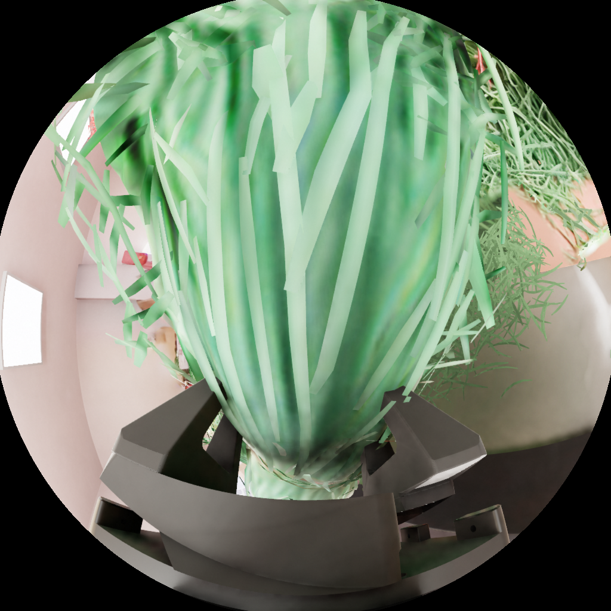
Operator: Determine whether the spot at pixel (257,500) is positioned at a distance of less than 0.05 meters from the camera. (Y/N)
Robot: Y.
Operator: Depth of the spot at pixel (233,422) from the viewer in m? Tell me briefly.
Robot: It's 0.076 meters away.
Operator: please estimate depth for the spot at pixel (265,130)
(in m) Tell me briefly.
Robot: Somewhere near 0.037 meters.
